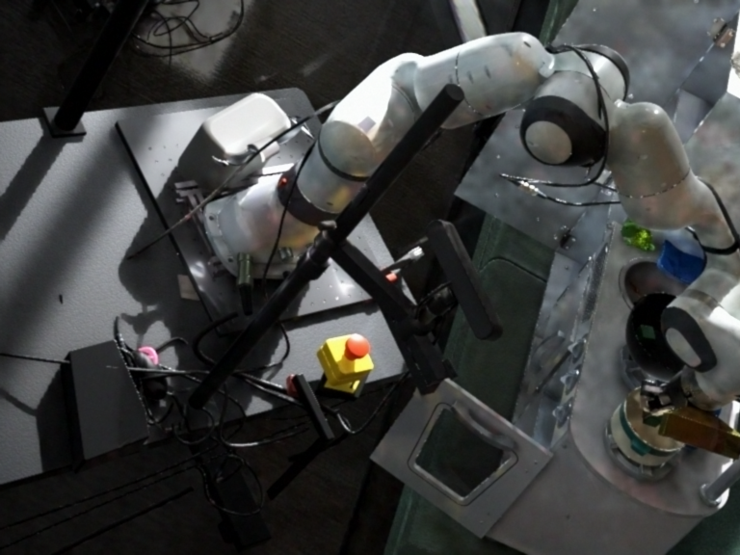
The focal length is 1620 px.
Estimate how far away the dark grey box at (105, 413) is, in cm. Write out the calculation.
Physical size ≈ 17.5 cm
Edge pixels: (95, 344), (112, 460)
Apparent size = √((112 − 95)² + (460 − 344)²) = 117 px
Depth = focal length × physical size ÷ apparent size = 1620 × 17.5 ÷ 117 = 242.3 cm
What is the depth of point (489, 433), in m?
2.74
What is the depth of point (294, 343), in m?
2.62
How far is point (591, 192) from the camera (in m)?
3.33
